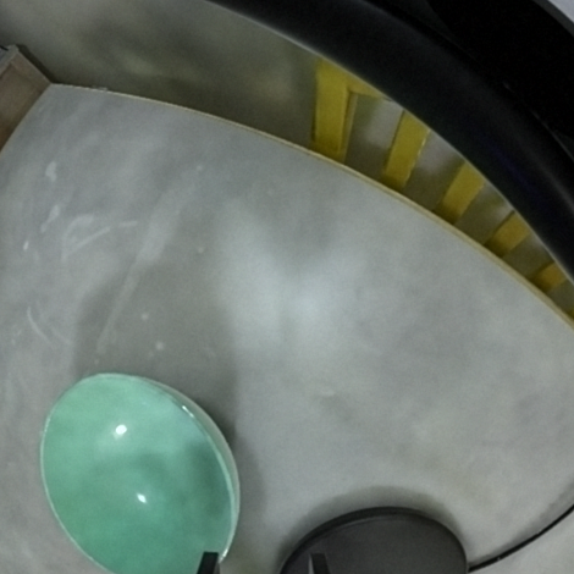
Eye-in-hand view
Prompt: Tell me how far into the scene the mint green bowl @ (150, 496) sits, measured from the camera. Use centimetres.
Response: Around 21.1 cm.

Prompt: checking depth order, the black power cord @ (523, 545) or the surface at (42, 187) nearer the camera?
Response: The black power cord @ (523, 545) is in front.

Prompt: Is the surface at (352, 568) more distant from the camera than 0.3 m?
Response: no

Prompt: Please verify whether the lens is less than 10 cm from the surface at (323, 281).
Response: no

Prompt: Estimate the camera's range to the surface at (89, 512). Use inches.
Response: Close to 7.0 in.

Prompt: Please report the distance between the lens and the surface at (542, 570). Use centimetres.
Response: I'd say 16.2 cm.

